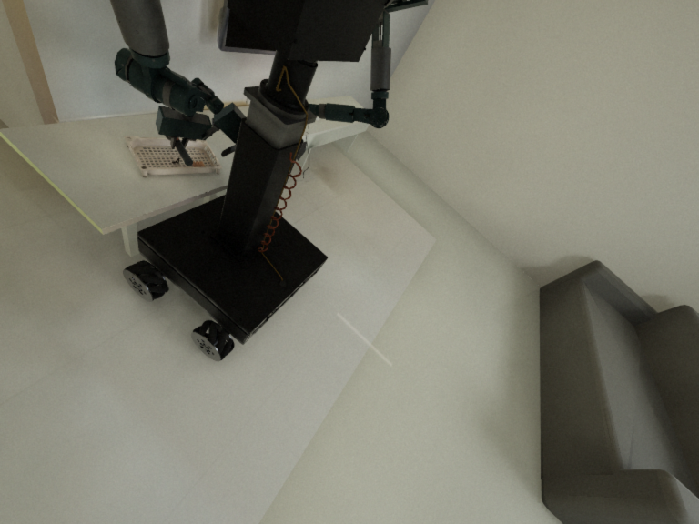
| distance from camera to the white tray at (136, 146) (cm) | 102 |
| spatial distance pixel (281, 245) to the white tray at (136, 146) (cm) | 65 |
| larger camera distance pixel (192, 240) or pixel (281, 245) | pixel (281, 245) |
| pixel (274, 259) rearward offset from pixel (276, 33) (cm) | 70 |
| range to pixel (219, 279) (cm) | 104 |
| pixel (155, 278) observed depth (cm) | 104 |
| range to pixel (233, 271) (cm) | 109 |
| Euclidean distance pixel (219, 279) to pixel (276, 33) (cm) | 81 |
